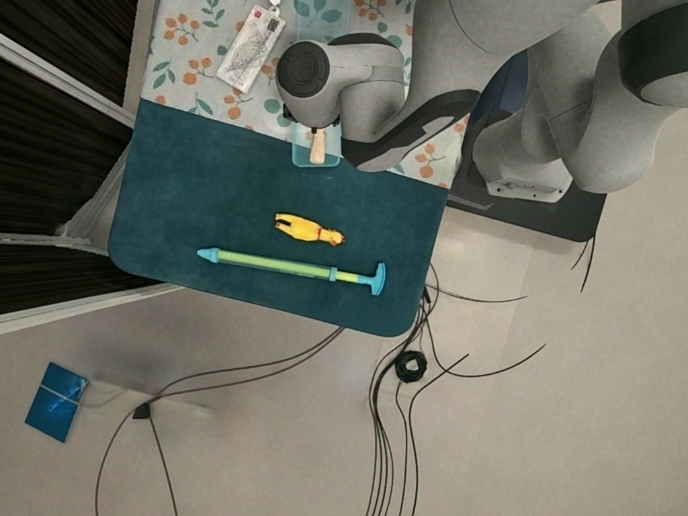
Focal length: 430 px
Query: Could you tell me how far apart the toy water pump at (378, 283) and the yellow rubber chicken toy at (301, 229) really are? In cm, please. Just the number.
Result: 20.3
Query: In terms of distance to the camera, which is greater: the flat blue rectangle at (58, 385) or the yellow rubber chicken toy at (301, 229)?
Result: flat blue rectangle
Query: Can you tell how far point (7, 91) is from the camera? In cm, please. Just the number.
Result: 99.6
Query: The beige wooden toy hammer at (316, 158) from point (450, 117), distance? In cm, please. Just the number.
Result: 48.6
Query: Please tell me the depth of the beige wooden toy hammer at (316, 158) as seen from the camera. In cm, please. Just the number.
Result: 92.4
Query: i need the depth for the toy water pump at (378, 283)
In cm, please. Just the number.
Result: 93.6
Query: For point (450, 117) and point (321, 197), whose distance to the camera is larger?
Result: point (321, 197)
